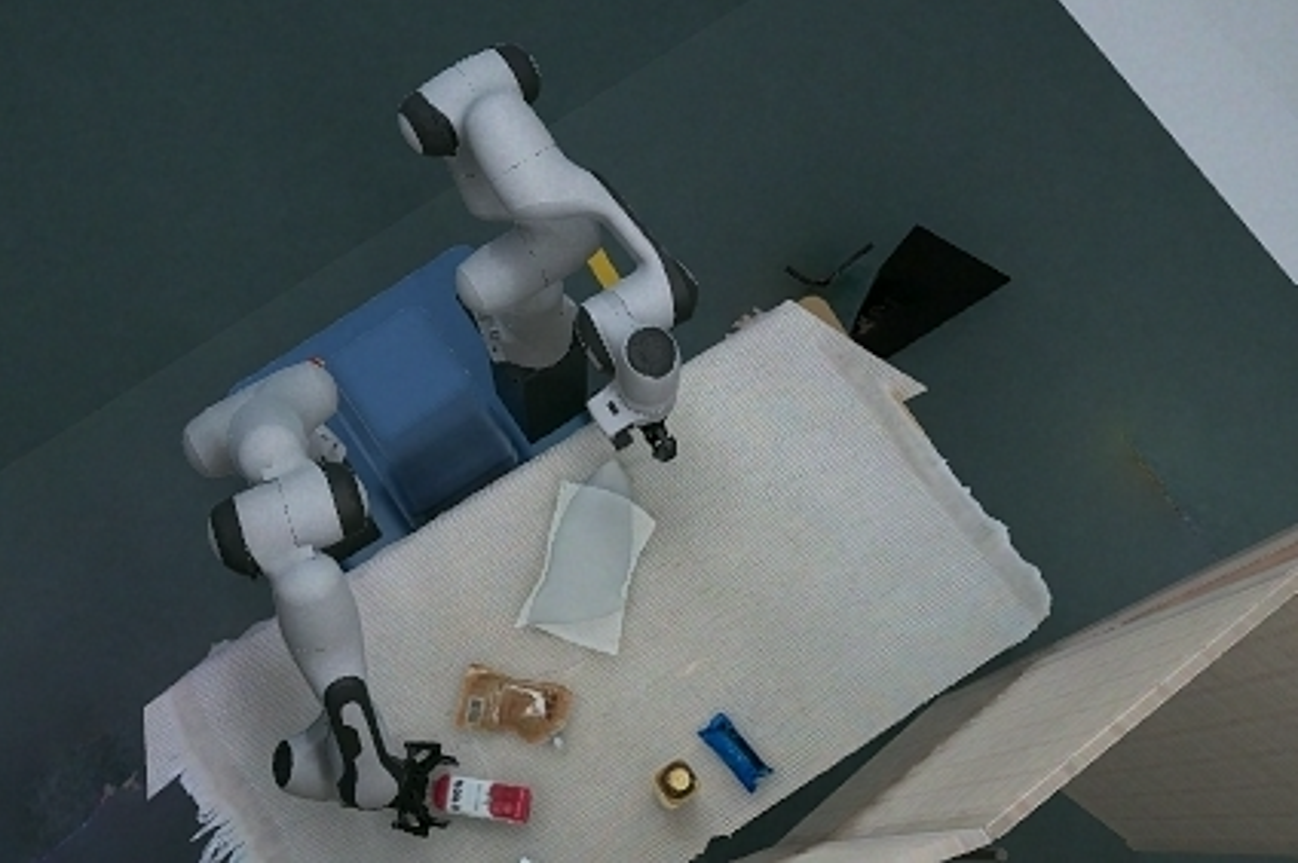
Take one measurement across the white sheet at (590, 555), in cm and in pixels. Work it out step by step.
True size ≈ 26.3 cm
Opposite edges: (566, 639), (609, 493)
Size in the image = √((609 − 566)² + (639 − 493)²) = 152 px
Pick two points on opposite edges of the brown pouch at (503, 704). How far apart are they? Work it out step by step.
True size ≈ 17.8 cm
Opposite edges: (462, 694), (565, 720)
Size in the image = √((565 − 462)² + (720 − 694)²) = 106 px
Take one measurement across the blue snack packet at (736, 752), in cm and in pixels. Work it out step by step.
True size ≈ 11.4 cm
Opposite edges: (710, 723), (758, 777)
Size in the image = √((758 − 710)² + (777 − 723)²) = 72 px
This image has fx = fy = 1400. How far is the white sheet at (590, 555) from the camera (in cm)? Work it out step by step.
Depth = focal length × true size / size in the image = 1400 × 26.3 / 152 = 242.2 cm
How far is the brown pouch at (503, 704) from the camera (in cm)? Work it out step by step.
Depth = focal length × true size / size in the image = 1400 × 17.8 / 106 = 235.1 cm
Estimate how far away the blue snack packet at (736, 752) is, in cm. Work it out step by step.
Depth = focal length × true size / size in the image = 1400 × 11.4 / 72 = 221.7 cm
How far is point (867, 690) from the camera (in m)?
2.36
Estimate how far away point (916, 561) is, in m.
2.43
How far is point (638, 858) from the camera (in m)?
2.29
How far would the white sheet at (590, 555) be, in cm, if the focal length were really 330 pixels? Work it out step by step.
Depth = focal length × true size / size in the image = 330 × 26.3 / 152 = 57.1 cm
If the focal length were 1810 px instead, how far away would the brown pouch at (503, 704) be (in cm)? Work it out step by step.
Depth = focal length × true size / size in the image = 1810 × 17.8 / 106 = 303.9 cm
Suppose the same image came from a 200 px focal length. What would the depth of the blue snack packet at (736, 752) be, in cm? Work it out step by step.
Depth = focal length × true size / size in the image = 200 × 11.4 / 72 = 31.7 cm
